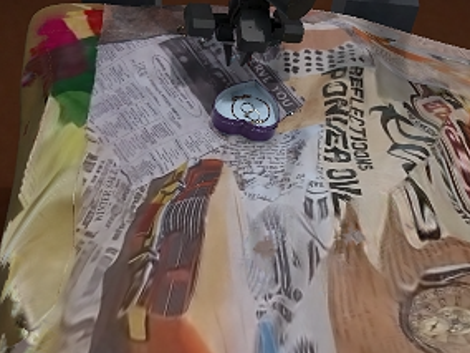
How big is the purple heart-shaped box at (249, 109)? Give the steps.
True size ~ 10.7 cm
Endpoints: (215, 100), (279, 117)
Size in the image = sqrt((279 - 215)**2 + (117 - 100)**2) = 66 px
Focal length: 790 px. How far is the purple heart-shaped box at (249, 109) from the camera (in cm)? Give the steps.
Depth = focal length * true size / size in the image = 790 * 10.7 / 66 = 128.1 cm
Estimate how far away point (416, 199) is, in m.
1.16
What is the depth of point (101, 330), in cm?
103.7
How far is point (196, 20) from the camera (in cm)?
120.4
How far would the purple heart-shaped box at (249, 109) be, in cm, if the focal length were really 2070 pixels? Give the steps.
Depth = focal length * true size / size in the image = 2070 * 10.7 / 66 = 335.6 cm
